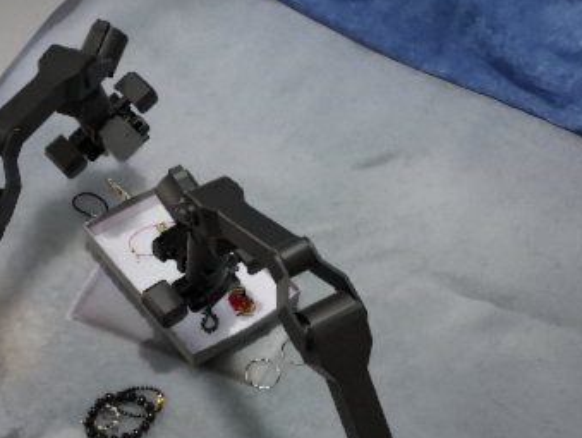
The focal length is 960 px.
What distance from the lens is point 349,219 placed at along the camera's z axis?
5.234ft

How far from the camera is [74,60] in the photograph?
1.26 m

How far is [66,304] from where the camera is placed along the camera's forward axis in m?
1.43

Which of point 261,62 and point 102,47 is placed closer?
point 102,47

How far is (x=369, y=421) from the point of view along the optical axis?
3.470 feet

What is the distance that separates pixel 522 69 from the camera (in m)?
1.81

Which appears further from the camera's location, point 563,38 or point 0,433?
point 563,38

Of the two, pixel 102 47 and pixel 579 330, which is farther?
pixel 579 330

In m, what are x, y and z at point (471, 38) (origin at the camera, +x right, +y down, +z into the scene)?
(0.338, -0.338, 1.847)

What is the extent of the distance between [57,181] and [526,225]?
2.575 ft

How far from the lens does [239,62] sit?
72.43 inches

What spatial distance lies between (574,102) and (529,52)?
0.12m

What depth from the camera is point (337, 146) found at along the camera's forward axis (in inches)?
67.14

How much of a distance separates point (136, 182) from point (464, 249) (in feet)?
1.82

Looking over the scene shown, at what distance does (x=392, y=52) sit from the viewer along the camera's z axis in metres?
1.92

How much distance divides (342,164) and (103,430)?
64.1cm

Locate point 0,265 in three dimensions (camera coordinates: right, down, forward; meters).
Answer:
(-0.451, 0.072, 1.469)

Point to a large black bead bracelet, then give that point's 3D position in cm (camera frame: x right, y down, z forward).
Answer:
(131, 397), at (-22.2, 24.8, 131.9)
